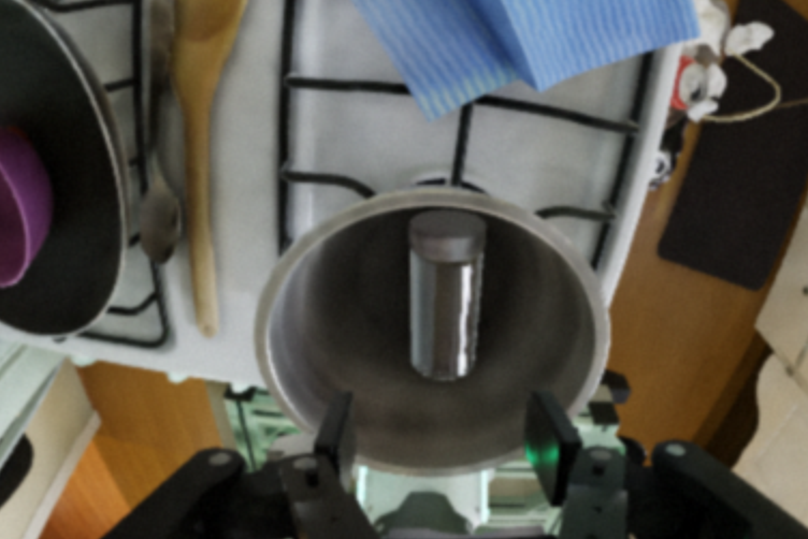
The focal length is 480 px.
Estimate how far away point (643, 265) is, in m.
1.356
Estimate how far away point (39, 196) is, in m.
0.244
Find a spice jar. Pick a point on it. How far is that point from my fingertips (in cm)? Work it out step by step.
Where the fingertips would meet: at (440, 412), depth ≈ 15.5 cm
Spice jar: at (437, 290), depth ≈ 26.3 cm
Ahead = object depth − fingertip depth = 26.3 − 15.5 = 10.8 cm
Right of the fingertips ≈ 0.5 cm
Down from the fingertips ≈ -4.2 cm
Total distance = √(ahead² + right² + down²) = √(10.8² + 0.5² + (-4.2)²) = 11.6 cm
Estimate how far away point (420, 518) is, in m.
0.467
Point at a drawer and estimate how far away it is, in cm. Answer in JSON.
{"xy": [789, 331], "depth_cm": 123.5}
